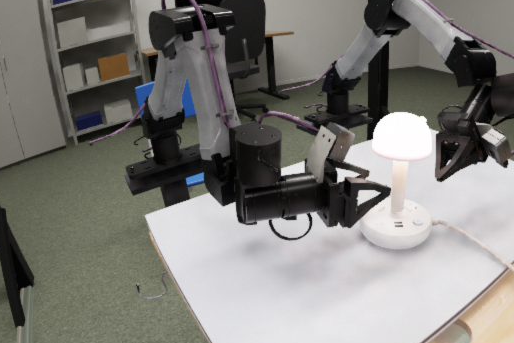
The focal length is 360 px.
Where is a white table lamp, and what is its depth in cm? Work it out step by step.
Position in the image: (396, 214)
Edges: (394, 248), (416, 115)
Span in the image = sqrt((416 - 394)**2 + (248 - 115)**2) = 135 px
Physical span ~ 19.8 cm
Depth = focal length * physical span / span in the image = 360 * 19.8 / 135 = 52.8 cm
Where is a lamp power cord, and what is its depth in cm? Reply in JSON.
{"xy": [447, 224], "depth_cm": 55.9}
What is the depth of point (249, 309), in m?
0.448
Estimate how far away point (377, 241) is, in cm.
54.2
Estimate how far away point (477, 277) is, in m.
0.474
